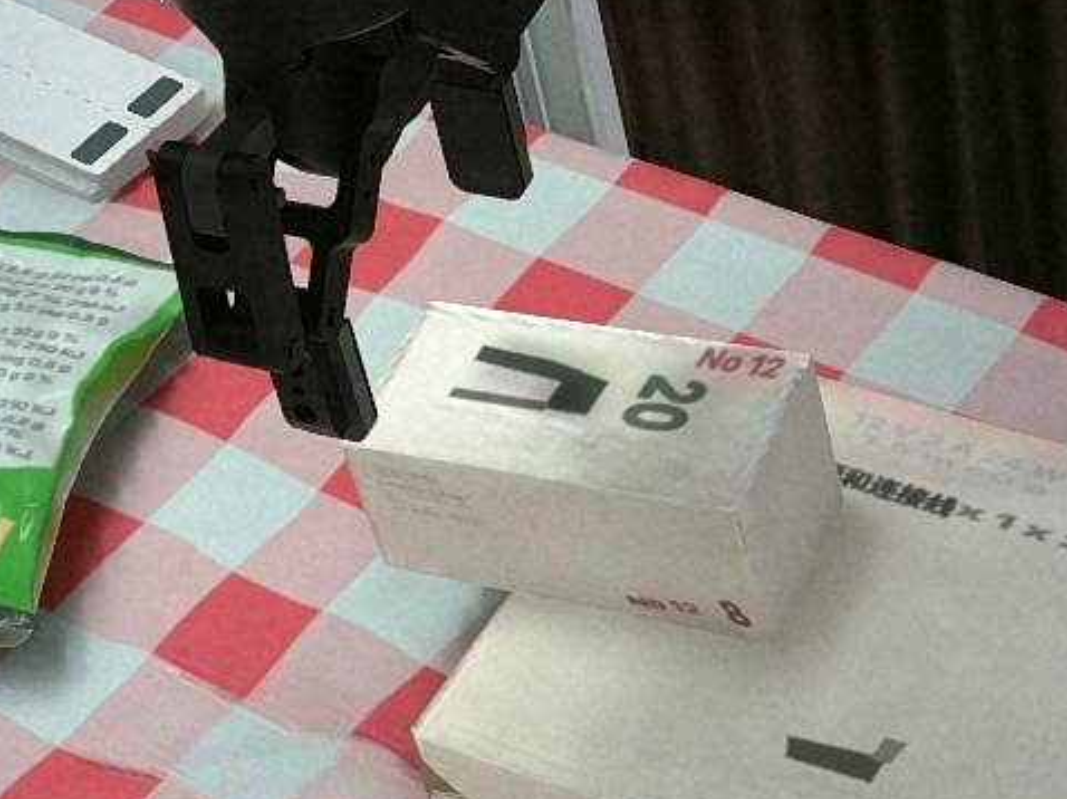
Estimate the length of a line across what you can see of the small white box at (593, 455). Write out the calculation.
Real size ≈ 7.9 cm
Edges: (564, 602), (620, 328)
Apparent size = √((620 - 564)² + (602 - 328)²) = 280 px
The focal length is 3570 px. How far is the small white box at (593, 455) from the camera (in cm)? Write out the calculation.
Distance from the camera = focal length · real size / apparent size = 3570 · 7.9 / 280 = 100.7 cm
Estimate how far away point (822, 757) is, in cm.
95.8
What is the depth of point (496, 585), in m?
1.024
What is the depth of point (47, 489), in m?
1.099
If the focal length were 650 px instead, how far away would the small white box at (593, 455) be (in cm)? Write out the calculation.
Distance from the camera = focal length · real size / apparent size = 650 · 7.9 / 280 = 18.3 cm
